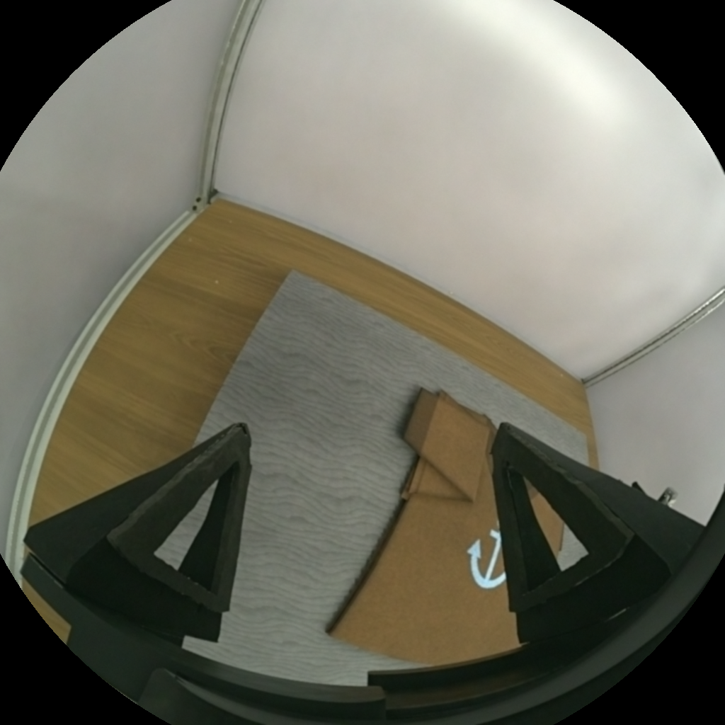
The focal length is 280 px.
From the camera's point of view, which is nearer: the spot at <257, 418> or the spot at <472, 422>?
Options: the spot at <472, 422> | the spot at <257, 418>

the spot at <257, 418>

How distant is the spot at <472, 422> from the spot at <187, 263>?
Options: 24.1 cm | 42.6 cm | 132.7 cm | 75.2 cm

42.6 cm

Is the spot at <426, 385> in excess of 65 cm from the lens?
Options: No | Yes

No

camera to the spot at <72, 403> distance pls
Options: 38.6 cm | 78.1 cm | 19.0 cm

19.0 cm

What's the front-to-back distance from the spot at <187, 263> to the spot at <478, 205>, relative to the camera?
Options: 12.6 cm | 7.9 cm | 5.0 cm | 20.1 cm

7.9 cm

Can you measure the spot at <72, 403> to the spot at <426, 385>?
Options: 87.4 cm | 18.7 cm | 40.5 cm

40.5 cm

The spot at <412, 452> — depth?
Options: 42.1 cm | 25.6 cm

25.6 cm

